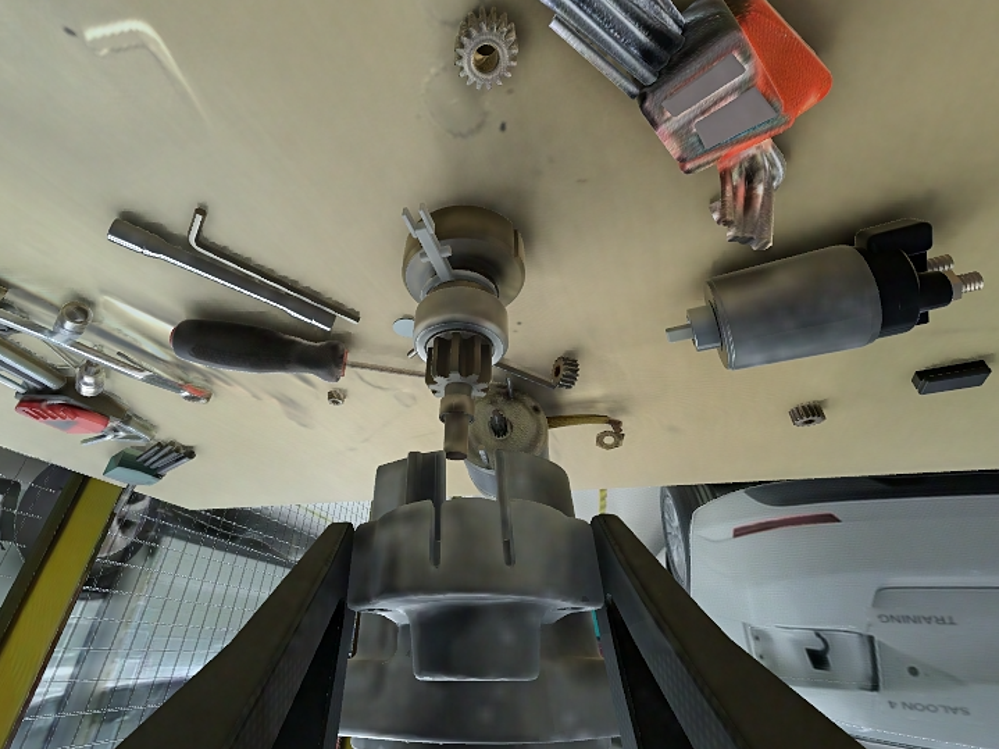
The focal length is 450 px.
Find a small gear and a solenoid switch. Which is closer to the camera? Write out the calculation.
Small gear: at (478, 32), depth ~ 14.0 cm
Solenoid switch: at (770, 310), depth ~ 20.3 cm
Comparison: 14.0 < 20.3
Closer: small gear
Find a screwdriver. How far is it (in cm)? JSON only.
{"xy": [195, 342], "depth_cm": 27.5}
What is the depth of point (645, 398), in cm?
35.1
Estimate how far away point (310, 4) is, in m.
0.15
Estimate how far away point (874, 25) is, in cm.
14.3
